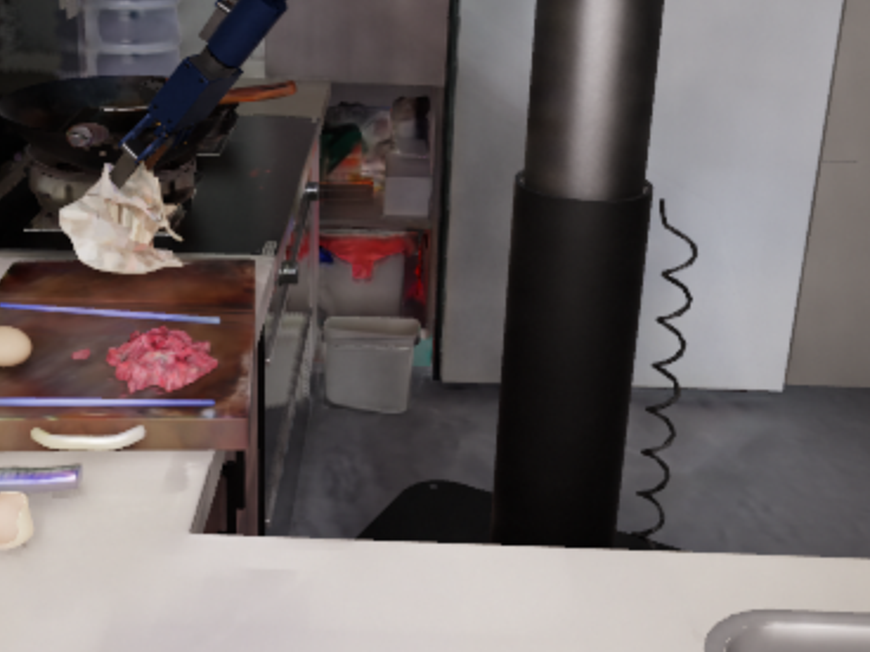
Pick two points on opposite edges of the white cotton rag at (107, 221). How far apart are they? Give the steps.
Physical span ≈ 13.5 cm
Endpoints: (64, 230), (174, 208)
Apparent span = √((174 − 64)² + (230 − 208)²) = 112 px
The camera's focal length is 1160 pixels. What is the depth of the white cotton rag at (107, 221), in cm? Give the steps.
Distance = focal length × physical span / apparent span = 1160 × 13.5 / 112 = 139.8 cm
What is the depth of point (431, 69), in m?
2.835
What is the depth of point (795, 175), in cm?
281.6
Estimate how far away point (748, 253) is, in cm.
288.2
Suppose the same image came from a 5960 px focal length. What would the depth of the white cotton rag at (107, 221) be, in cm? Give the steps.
Distance = focal length × physical span / apparent span = 5960 × 13.5 / 112 = 718.4 cm
